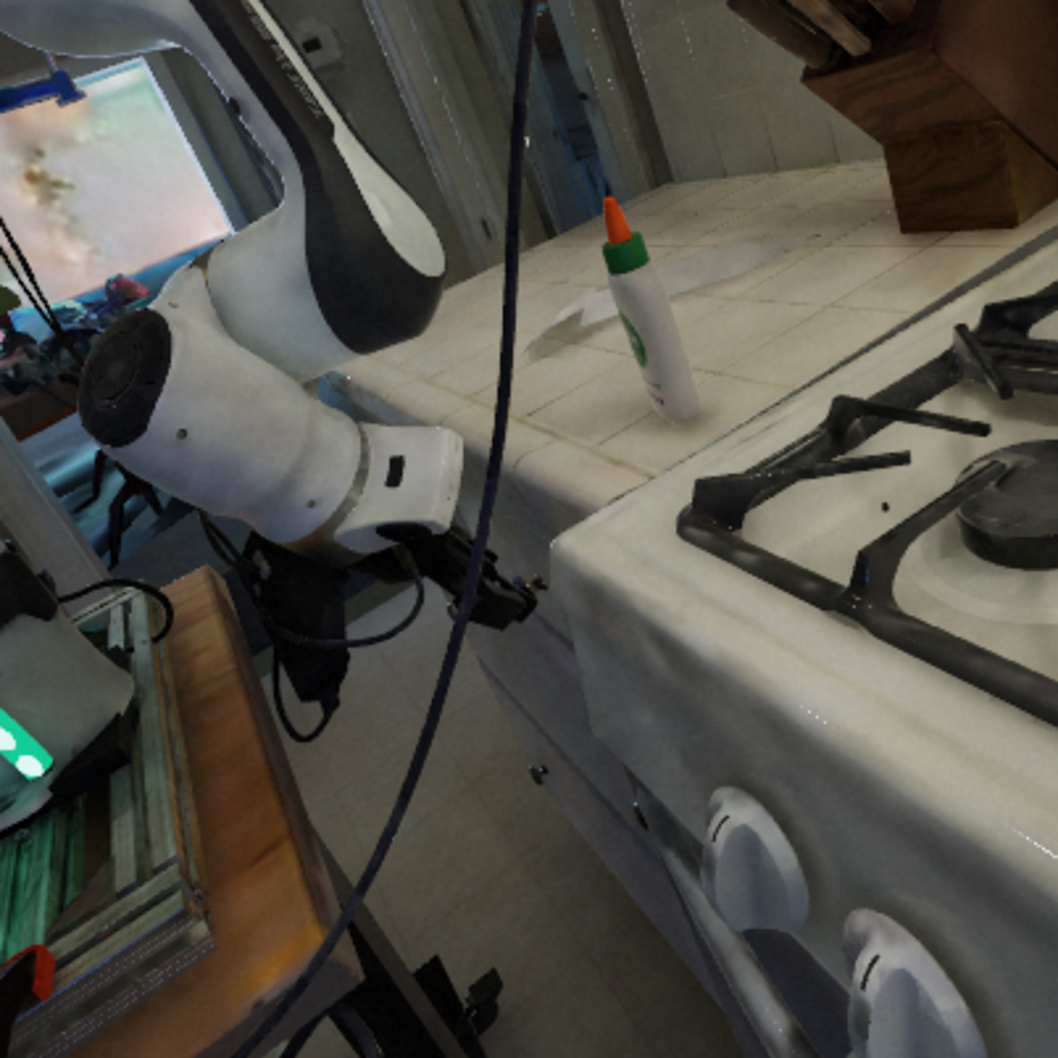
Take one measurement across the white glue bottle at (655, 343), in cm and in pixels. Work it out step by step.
Real span ≈ 10.1 cm
Endpoints: (631, 271), (682, 423)
Apparent span = √((682 - 631)² + (423 - 271)²) = 160 px
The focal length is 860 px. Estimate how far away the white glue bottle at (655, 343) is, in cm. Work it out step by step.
Depth = focal length × real span / apparent span = 860 × 10.1 / 160 = 54.3 cm
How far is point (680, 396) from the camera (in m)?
0.54
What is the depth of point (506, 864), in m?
1.47
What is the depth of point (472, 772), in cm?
169.4
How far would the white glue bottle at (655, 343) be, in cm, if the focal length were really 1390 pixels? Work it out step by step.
Depth = focal length × real span / apparent span = 1390 × 10.1 / 160 = 87.7 cm
